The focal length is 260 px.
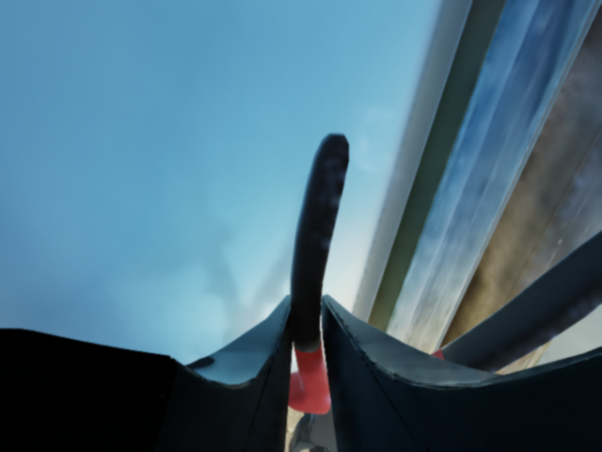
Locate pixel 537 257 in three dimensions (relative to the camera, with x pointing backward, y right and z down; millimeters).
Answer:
(-200, 183, 24)

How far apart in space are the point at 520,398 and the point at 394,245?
0.679 ft

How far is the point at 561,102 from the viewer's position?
187 millimetres

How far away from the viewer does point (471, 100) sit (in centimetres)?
15.4

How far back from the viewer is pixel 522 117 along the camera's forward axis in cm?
16.1

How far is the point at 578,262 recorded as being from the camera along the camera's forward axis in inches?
3.51

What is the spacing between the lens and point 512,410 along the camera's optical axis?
0.68 inches

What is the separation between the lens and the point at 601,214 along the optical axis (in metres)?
0.193

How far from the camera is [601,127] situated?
0.168 m

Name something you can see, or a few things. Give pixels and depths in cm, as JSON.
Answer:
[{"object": "long grey beam", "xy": [442, 255], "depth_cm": 19.3}]

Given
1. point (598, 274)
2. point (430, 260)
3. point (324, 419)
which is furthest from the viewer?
point (430, 260)

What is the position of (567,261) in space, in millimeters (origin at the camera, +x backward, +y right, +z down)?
(-92, 95, 13)

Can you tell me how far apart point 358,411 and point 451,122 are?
0.174 m

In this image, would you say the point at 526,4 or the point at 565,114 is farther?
the point at 565,114

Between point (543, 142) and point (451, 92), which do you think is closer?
point (451, 92)

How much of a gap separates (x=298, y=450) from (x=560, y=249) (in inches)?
9.34

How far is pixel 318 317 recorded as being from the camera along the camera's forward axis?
9.6 centimetres

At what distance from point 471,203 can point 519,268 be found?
0.080 metres
